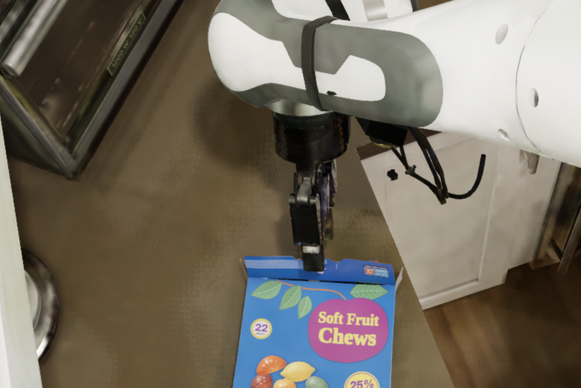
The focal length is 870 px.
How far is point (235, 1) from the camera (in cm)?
68.5
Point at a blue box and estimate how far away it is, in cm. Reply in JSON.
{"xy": [317, 345], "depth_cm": 95.3}
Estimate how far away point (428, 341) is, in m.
0.986
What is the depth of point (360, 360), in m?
0.934
